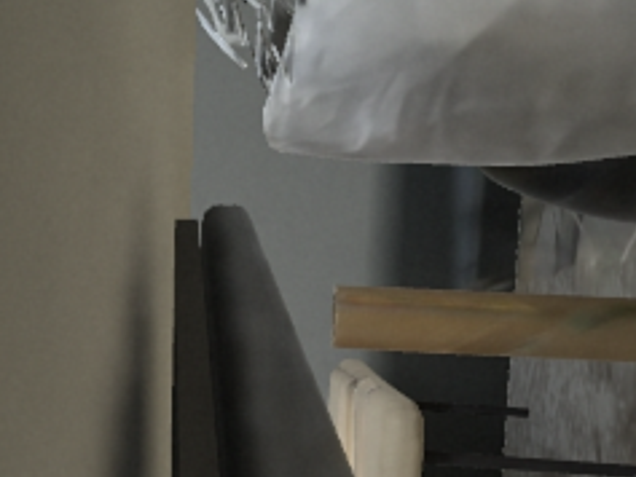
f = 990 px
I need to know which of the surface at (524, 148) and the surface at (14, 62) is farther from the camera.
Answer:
Of the surface at (524, 148) and the surface at (14, 62), the camera is farther from the surface at (524, 148).
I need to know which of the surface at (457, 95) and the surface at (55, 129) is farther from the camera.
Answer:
Of the surface at (457, 95) and the surface at (55, 129), the camera is farther from the surface at (457, 95).
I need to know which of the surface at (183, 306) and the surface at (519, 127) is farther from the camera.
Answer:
Of the surface at (183, 306) and the surface at (519, 127), the camera is farther from the surface at (519, 127).
